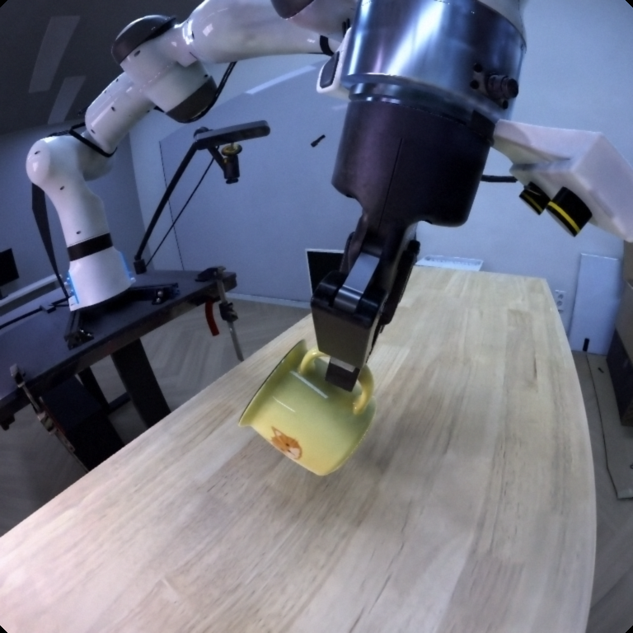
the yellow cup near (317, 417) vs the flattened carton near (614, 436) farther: flattened carton
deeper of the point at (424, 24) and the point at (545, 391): point at (545, 391)
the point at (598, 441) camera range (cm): 81
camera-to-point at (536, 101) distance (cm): 103
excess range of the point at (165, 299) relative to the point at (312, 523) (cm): 40
